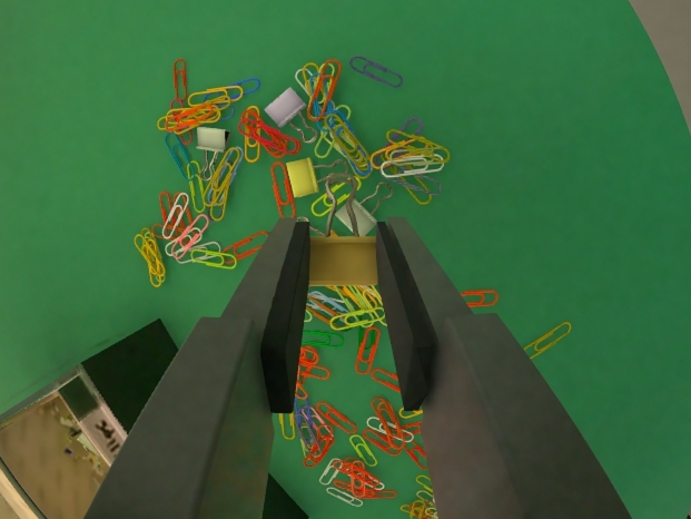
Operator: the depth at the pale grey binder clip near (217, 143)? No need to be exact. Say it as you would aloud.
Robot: sixteen centimetres
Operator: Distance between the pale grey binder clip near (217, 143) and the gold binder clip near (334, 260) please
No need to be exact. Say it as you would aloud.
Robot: twelve centimetres
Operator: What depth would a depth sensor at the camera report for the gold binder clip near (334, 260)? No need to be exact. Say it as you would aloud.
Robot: eight centimetres
